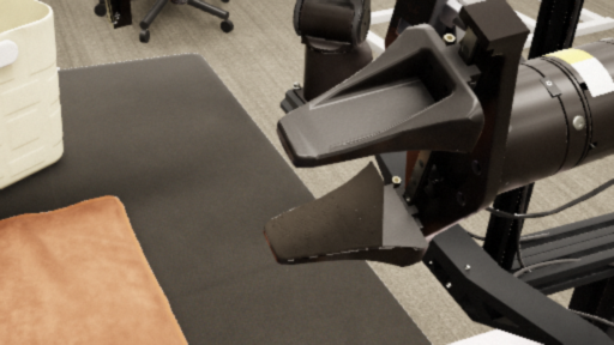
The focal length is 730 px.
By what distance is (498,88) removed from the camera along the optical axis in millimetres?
287

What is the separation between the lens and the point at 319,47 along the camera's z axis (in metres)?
1.004

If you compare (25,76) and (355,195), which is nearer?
(355,195)

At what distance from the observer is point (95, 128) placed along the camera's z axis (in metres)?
1.039

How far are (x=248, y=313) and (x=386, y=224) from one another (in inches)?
16.64

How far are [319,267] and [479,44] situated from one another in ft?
1.845

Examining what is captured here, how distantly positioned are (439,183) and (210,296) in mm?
463

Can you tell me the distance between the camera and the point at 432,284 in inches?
75.62

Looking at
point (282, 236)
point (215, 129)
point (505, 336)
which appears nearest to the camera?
point (282, 236)

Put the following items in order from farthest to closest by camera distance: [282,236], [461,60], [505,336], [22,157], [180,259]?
[505,336]
[22,157]
[180,259]
[282,236]
[461,60]

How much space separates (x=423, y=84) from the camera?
0.301 m

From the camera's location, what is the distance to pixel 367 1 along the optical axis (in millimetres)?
986

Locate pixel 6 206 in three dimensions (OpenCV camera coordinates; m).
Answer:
(-0.360, 0.041, 0.879)

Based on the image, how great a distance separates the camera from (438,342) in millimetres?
1751

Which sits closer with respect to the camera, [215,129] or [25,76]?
[25,76]

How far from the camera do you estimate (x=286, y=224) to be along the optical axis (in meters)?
0.350

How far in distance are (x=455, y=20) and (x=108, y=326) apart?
50.5 centimetres

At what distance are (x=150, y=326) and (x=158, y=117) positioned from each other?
1.390 feet

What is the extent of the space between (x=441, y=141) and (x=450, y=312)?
162.5 centimetres

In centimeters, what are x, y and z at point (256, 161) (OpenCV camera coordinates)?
(-6.9, -1.5, 99.1)

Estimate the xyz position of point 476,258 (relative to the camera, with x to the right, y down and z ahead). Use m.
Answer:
(0.204, 0.103, 0.883)

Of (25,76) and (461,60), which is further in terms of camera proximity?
(25,76)

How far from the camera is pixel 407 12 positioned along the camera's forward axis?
37.1 cm
